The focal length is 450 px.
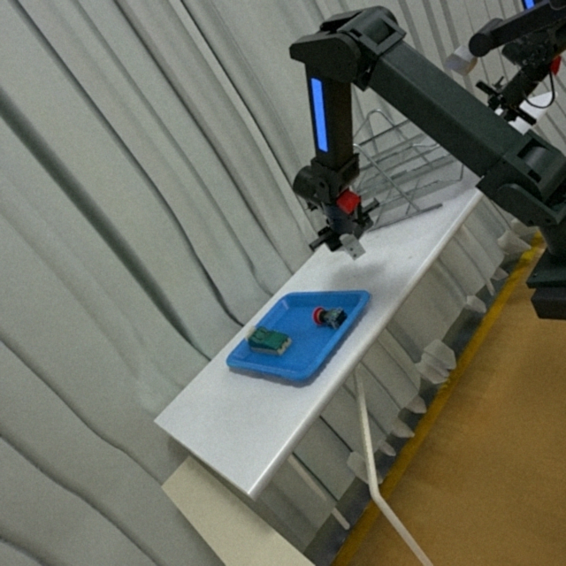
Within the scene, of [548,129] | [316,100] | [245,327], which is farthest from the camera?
[548,129]

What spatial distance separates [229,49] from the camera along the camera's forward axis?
1.224 m

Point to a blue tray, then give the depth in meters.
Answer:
(303,359), 0.918 meters

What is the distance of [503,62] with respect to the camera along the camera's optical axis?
6.626 feet

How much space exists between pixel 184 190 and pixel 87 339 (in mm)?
416

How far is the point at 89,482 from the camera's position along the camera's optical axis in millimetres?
1037

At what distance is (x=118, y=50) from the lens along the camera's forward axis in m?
1.019

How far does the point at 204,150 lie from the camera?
1.149 metres

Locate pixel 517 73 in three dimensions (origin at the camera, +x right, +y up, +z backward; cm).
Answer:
(53.6, 47.8, -103.4)

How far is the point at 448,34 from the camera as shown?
1754 millimetres

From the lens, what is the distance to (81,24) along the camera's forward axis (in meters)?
0.976

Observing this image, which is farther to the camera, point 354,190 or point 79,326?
point 354,190

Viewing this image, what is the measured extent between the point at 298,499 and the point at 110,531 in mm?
497

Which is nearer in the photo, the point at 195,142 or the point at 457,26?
the point at 195,142

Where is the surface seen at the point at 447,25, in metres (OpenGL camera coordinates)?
(0.651, 1.018, -1.786)

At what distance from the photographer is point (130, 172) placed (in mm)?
1053

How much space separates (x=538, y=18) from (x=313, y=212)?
0.856 meters

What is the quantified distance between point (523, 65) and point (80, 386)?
1.226m
